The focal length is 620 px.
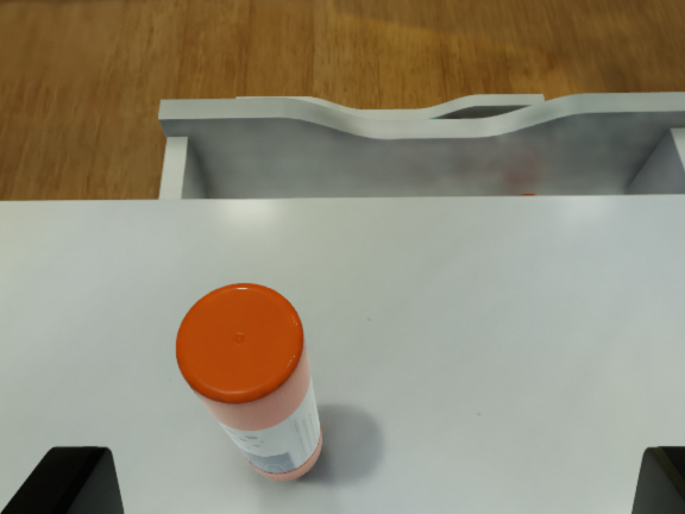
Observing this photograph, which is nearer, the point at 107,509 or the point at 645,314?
the point at 107,509

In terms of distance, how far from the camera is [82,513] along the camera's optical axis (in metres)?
0.071

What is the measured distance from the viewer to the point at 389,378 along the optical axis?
230mm

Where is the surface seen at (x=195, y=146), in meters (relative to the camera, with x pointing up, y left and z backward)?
(0.067, 0.090, -0.380)

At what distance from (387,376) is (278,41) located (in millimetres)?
1232

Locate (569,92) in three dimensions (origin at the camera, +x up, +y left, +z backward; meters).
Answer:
(0.344, -0.473, -1.268)

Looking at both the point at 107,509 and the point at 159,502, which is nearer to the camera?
the point at 107,509

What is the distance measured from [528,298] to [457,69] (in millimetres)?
1145

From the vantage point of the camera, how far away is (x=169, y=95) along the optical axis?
4.160 ft

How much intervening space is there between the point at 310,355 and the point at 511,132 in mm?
214

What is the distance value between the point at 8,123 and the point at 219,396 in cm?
131.1

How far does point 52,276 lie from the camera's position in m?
0.252

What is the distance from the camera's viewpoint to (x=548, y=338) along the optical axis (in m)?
0.237

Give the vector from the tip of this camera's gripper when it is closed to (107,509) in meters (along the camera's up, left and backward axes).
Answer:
(-0.001, 0.034, 0.010)

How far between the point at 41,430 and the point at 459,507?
0.150 m

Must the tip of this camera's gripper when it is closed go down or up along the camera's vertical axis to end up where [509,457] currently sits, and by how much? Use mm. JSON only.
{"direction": "down", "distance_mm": 41}

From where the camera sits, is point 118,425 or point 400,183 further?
point 400,183

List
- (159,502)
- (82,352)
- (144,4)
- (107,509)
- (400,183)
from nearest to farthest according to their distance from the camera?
(107,509) < (159,502) < (82,352) < (400,183) < (144,4)

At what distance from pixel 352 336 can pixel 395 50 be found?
1193 mm

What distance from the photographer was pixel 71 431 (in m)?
0.223

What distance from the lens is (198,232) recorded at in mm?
261

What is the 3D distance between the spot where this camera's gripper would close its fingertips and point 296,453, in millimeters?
100

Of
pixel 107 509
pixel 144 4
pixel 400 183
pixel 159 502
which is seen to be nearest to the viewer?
pixel 107 509

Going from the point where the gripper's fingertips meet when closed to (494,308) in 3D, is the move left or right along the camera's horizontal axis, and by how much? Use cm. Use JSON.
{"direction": "right", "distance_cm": 5.5}

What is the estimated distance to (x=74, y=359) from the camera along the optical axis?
0.772ft

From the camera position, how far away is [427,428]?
0.221 meters

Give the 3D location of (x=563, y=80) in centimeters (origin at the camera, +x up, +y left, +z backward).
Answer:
(37.3, -46.6, -128.4)
